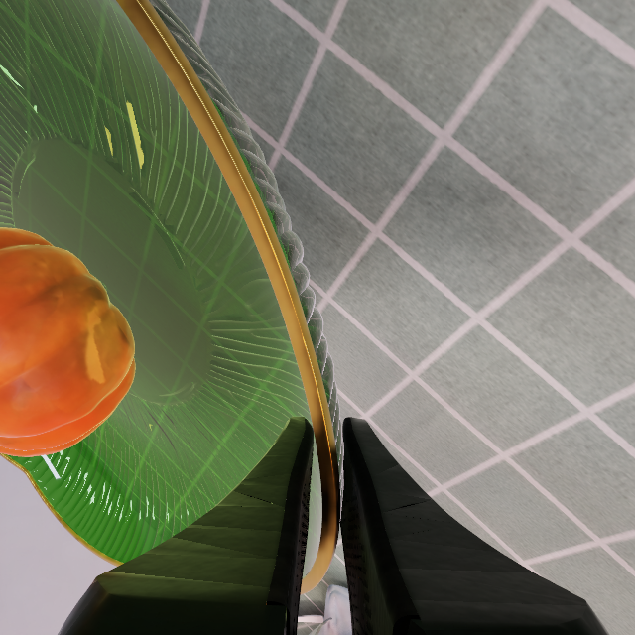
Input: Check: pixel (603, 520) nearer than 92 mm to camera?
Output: No
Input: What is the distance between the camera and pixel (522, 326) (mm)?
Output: Roughly 147 mm
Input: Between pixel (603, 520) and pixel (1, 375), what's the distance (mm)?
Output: Roughly 211 mm
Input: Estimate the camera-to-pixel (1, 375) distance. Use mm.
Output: Roughly 129 mm
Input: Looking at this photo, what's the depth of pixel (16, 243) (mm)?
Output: Roughly 148 mm
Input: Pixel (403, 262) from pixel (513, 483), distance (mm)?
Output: Roughly 102 mm
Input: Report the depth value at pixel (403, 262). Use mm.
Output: Roughly 160 mm
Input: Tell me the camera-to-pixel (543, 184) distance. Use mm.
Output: Roughly 125 mm
